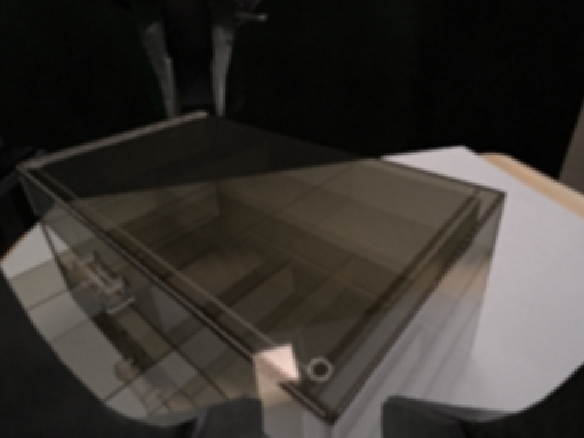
Should the end effector go left or right so it's aligned with the spot at 571,361? Tell me briefly. I'd say right.
From the jaws, how far left or right is the spot at 484,327, in cm? Tell me briefly. My estimate is 10.5 centimetres right.
How much more must the gripper move forward for its fingers to be level with the spot at 484,327, in cm? Tell me briefly. About 12.0 centimetres.
